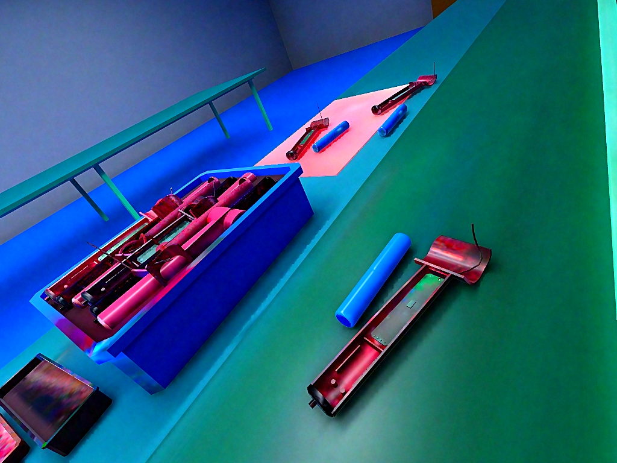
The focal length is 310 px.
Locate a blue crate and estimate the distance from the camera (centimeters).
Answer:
[157, 286], 39.7 centimeters

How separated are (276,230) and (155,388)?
264mm

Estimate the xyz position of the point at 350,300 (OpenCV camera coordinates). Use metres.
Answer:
(0.046, 0.076, 0.344)

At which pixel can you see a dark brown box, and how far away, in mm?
(41,395), 413 mm

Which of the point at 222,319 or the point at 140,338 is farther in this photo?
the point at 222,319

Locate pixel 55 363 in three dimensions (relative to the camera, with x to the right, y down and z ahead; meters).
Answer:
(-0.357, 0.186, 0.439)

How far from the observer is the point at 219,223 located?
0.458 m

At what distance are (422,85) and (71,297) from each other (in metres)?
0.997

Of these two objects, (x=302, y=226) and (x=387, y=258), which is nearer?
(x=387, y=258)

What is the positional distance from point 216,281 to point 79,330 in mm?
159

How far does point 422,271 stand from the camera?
35.1 centimetres

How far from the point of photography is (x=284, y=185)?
1.628 feet

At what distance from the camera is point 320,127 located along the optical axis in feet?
3.124

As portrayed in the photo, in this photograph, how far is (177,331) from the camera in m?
0.378

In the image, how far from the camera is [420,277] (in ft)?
1.151

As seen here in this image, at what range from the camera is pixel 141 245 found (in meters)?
0.489

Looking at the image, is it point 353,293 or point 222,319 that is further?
point 222,319

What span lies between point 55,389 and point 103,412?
9.7 centimetres

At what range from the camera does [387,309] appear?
331mm
